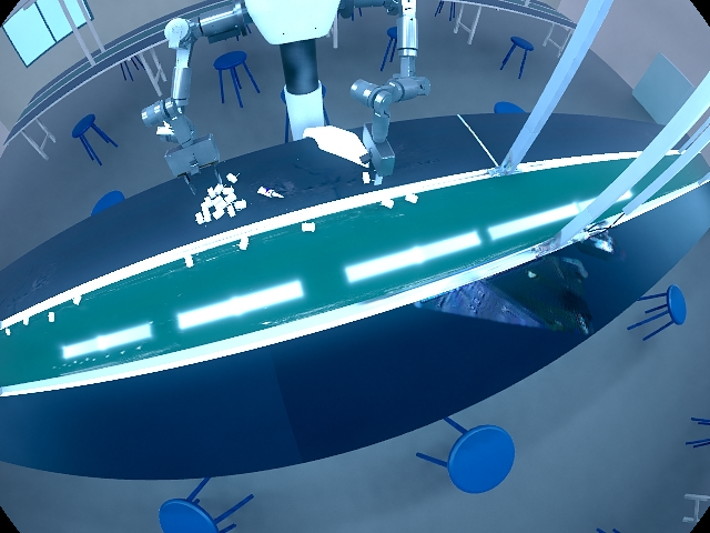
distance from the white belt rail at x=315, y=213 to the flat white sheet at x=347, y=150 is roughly 0.313 m
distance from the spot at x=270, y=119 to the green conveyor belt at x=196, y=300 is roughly 1.933 m
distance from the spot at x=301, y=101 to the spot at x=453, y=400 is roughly 1.215 m
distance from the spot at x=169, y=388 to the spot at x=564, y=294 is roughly 1.368 m
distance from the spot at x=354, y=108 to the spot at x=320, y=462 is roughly 2.572 m
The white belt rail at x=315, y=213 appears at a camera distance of 0.968 m.
